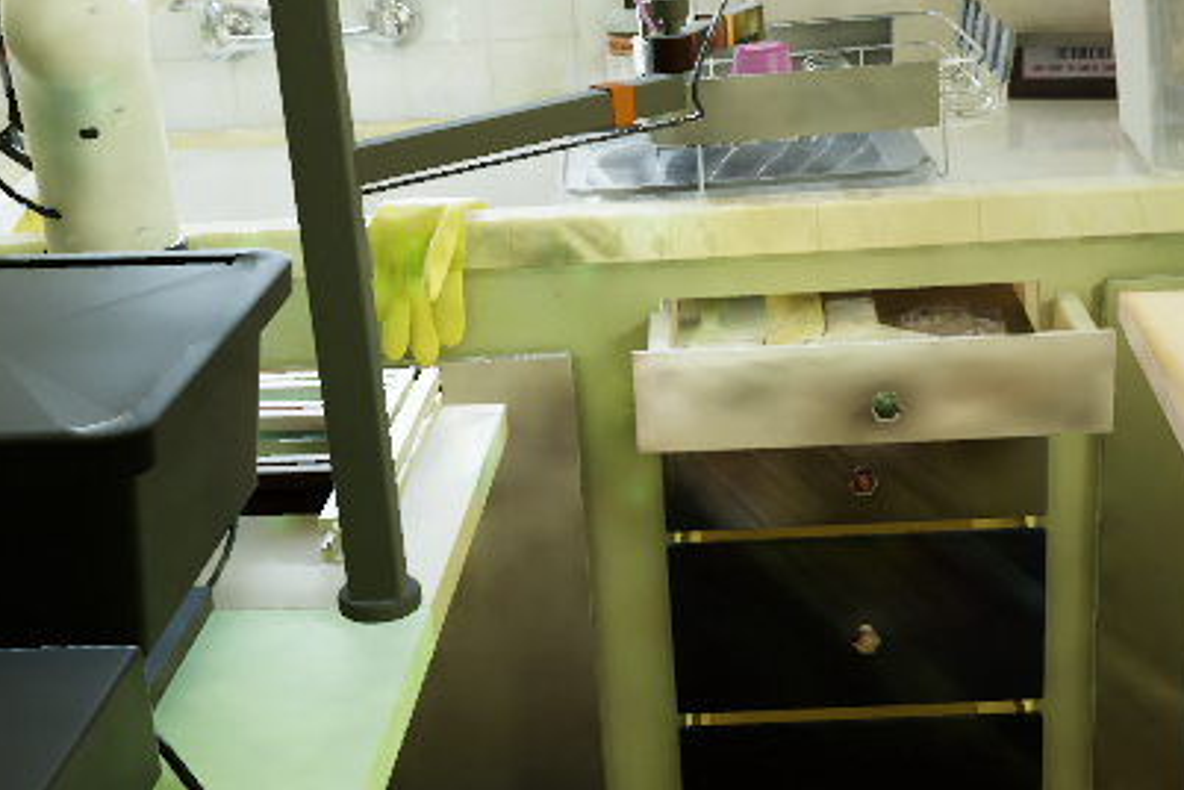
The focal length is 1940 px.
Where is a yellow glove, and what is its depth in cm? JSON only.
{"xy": [407, 266], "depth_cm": 194.2}
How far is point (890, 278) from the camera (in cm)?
197.4
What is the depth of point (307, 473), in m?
1.538
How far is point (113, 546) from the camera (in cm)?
118.4
